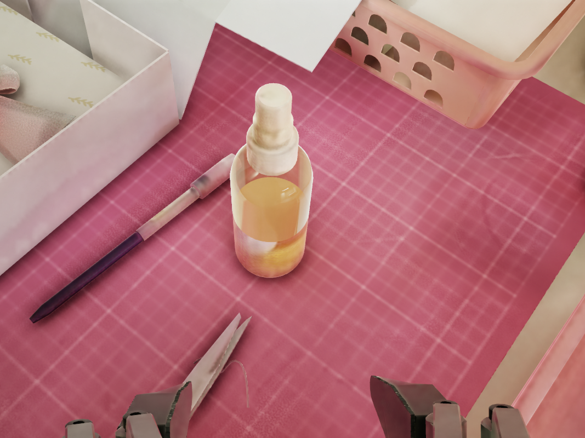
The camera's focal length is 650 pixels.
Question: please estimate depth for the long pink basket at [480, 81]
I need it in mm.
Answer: 390 mm

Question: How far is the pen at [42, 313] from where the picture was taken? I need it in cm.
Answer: 34.8 cm

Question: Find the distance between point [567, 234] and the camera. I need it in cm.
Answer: 39.6 cm

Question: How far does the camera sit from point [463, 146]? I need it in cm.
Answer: 42.7 cm

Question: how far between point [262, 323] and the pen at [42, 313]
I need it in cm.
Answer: 11.9 cm

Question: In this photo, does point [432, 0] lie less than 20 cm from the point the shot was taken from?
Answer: no

